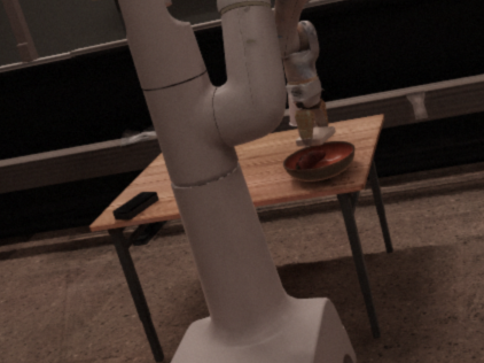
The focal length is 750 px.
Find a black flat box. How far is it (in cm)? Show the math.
Pixel: (133, 206)
Edges: (115, 219), (156, 191)
Span in pixels = √((156 - 115)² + (219 - 191)²) = 50 px
Real span ≈ 14.1 cm
Distance = focal length · real span / span in pixels = 750 · 14.1 / 50 = 211.5 cm
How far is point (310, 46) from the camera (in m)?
1.961
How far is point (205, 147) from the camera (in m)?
1.574
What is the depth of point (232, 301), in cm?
166.2
